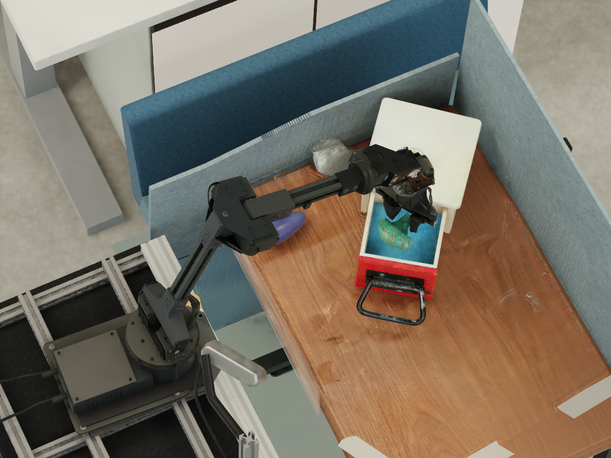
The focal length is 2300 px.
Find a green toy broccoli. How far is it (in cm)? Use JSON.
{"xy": [395, 231], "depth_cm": 324.8}
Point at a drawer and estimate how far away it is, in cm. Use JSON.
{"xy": [404, 275], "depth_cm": 328.0}
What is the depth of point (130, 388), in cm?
321.7
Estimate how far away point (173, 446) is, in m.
3.263
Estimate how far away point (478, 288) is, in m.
3.346
